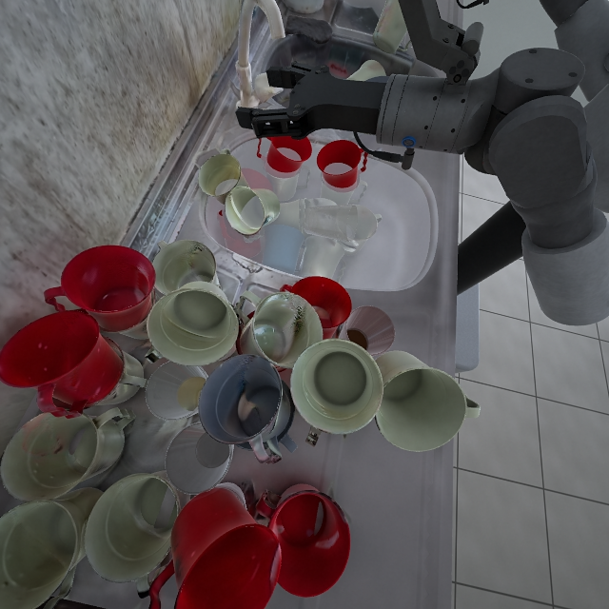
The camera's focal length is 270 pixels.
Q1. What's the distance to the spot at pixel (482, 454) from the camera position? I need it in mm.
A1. 1245

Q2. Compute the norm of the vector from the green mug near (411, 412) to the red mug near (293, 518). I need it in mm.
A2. 210

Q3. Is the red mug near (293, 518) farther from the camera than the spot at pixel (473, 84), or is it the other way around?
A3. red mug near (293, 518)

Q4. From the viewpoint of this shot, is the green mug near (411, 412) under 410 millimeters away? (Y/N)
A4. Y

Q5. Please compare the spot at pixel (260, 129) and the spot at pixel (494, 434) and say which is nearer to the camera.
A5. spot at pixel (260, 129)

